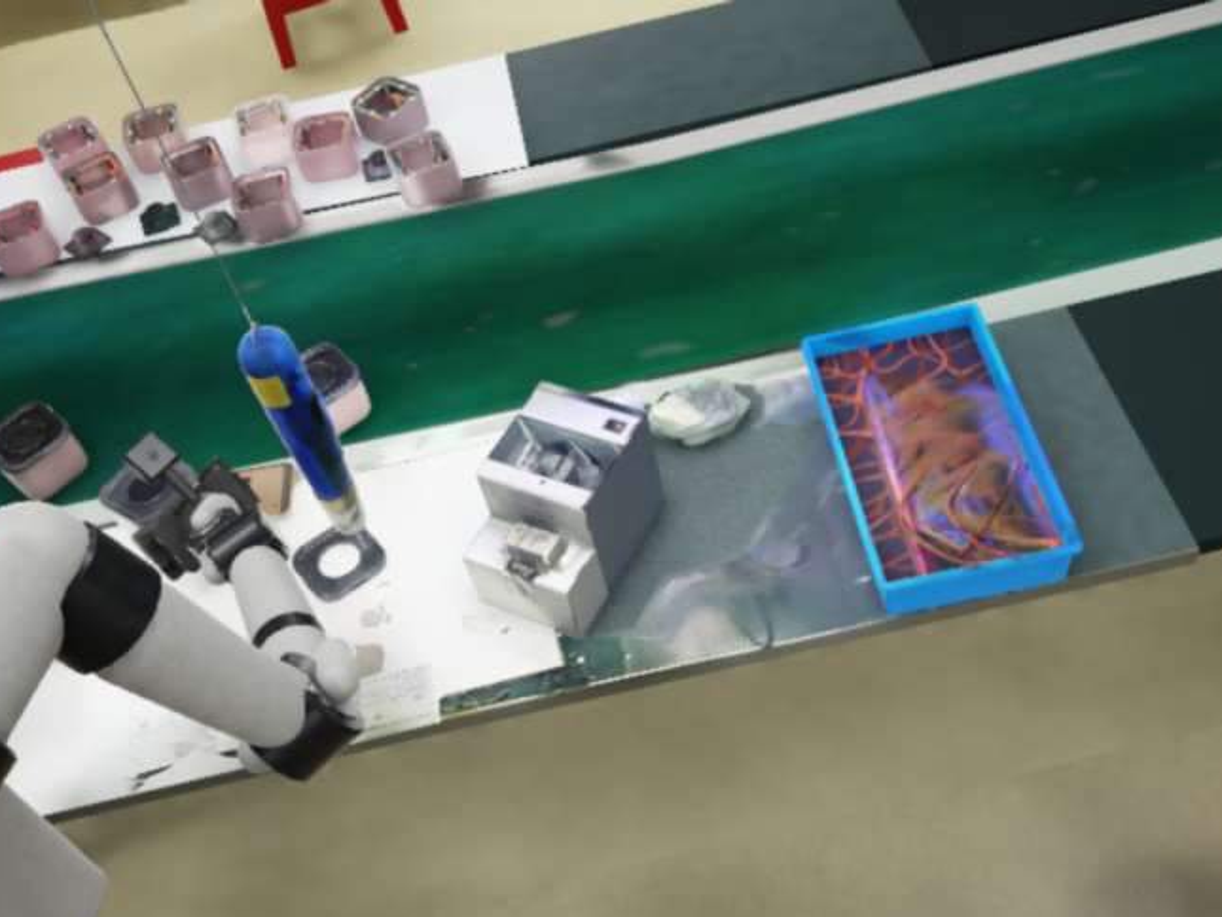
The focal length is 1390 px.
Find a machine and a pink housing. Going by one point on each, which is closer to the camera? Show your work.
Machine: pixel (557, 554), depth ≈ 137.4 cm
Pink housing: pixel (258, 213), depth ≈ 183.7 cm
Depths: 137.4 < 183.7
Answer: machine
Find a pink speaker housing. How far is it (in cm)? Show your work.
Pixel: (50, 468)
Opposite edges: (15, 486), (84, 454)
Span in the image = √((84 − 15)² + (486 − 454)²) = 76 px
Actual span ≈ 8.5 cm
Depth = focal length × actual span / span in the image = 1390 × 8.5 / 76 = 155.5 cm
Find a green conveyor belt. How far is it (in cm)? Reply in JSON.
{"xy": [889, 192], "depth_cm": 176.8}
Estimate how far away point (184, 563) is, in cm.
146.2
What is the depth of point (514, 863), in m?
2.088
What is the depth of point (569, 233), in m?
1.808
